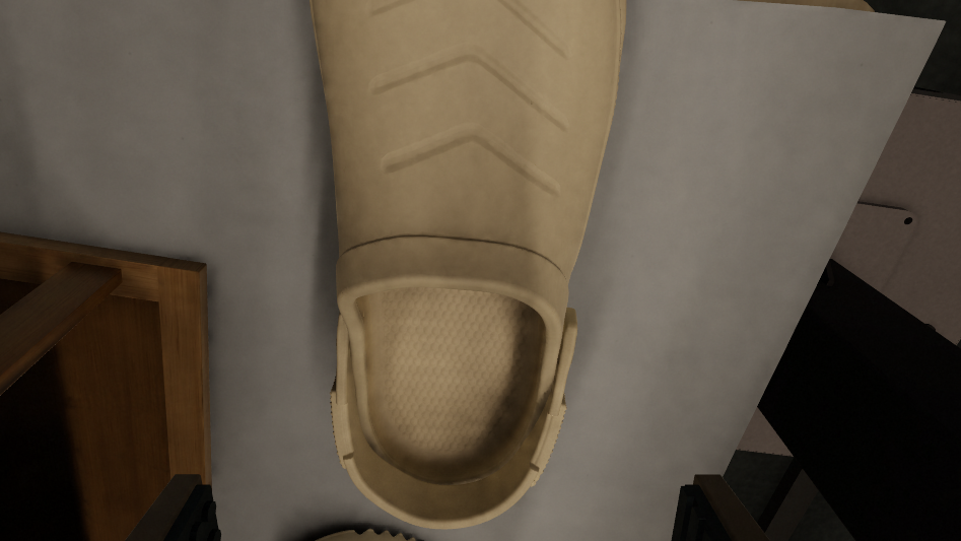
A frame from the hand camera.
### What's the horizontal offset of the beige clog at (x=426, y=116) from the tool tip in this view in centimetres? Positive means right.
-0.6

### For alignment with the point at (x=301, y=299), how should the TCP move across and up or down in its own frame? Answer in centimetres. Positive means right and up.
[-7.2, -3.8]

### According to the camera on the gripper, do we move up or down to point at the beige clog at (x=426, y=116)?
up

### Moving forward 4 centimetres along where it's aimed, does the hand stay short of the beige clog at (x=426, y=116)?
Yes.

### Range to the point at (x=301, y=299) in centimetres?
25.8

